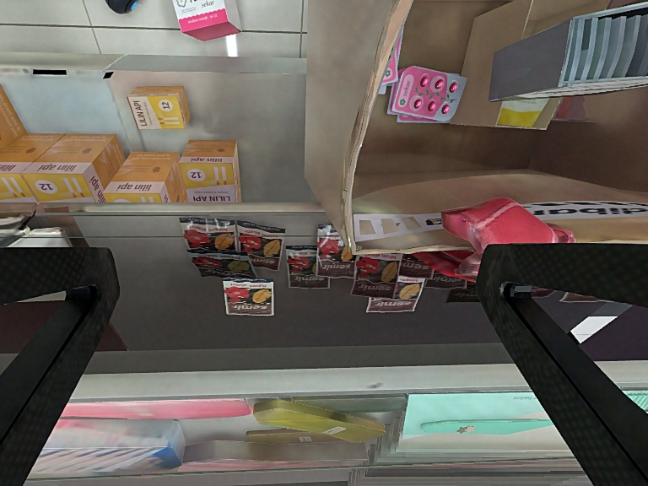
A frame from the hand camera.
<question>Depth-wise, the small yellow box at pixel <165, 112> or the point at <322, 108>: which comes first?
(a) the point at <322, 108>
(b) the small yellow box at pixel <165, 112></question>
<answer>a</answer>
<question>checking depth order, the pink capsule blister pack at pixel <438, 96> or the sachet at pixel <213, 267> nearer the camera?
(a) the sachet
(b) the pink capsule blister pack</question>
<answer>a</answer>
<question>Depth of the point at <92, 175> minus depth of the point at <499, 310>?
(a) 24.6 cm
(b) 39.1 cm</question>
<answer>b</answer>
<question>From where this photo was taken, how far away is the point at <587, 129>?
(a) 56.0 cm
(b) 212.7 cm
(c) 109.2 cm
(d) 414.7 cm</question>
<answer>a</answer>
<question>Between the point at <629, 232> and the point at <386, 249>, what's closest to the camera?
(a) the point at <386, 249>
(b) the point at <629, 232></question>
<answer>a</answer>
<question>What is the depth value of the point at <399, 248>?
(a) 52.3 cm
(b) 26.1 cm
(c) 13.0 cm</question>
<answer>b</answer>
